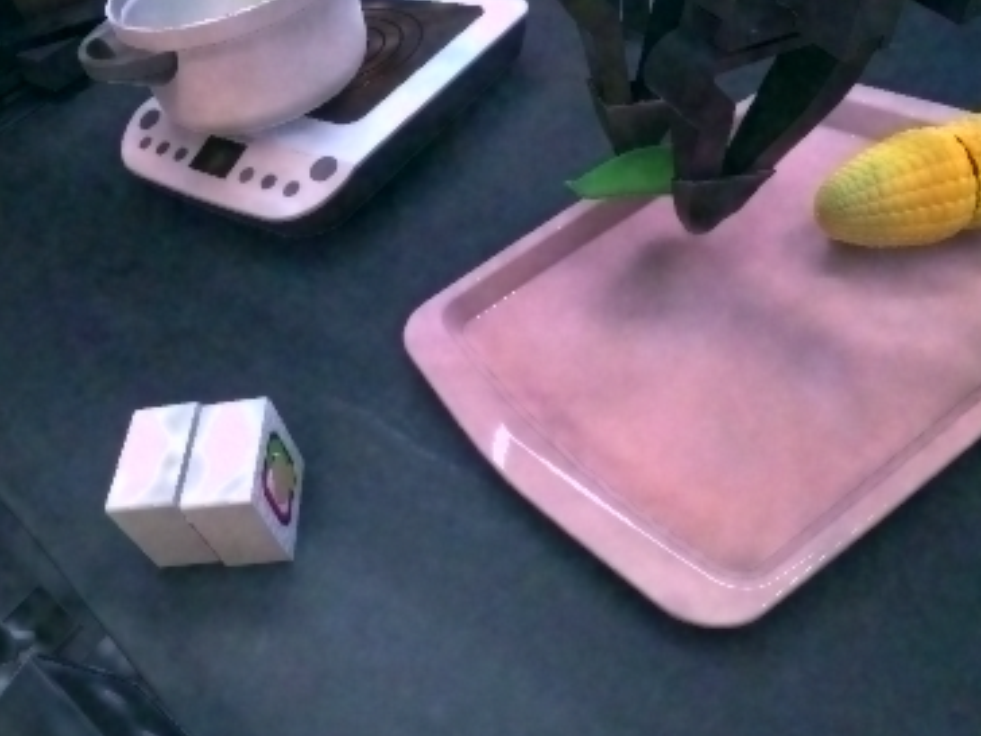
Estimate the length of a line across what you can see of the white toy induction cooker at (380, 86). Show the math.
Actual size ≈ 19.5 cm
Endpoints: (178, 198), (527, 5)
Size in pixels = √((527 - 178)² + (198 - 5)²) = 399 px
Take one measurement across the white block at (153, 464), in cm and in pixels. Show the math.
Actual size ≈ 4.9 cm
Endpoints: (147, 410), (166, 566)
Size in pixels = √((166 - 147)² + (566 - 410)²) = 157 px
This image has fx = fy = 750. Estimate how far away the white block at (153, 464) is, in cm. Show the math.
Depth = focal length · actual size / size in pixels = 750 · 4.9 / 157 = 23.4 cm
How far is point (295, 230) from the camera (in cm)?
32.5
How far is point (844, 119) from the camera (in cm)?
30.3
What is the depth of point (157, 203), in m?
0.392
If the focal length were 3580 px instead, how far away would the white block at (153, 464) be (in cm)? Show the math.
Depth = focal length · actual size / size in pixels = 3580 · 4.9 / 157 = 111.7 cm
